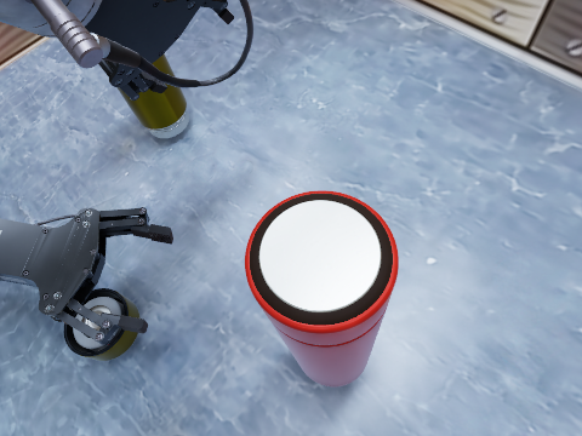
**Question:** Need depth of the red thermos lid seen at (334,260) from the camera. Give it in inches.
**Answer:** Somewhere near 6.5 inches.

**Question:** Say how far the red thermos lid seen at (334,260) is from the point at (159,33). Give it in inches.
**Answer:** About 7.4 inches, straight-line.

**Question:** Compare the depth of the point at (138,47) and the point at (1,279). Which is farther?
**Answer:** That's the point at (1,279).

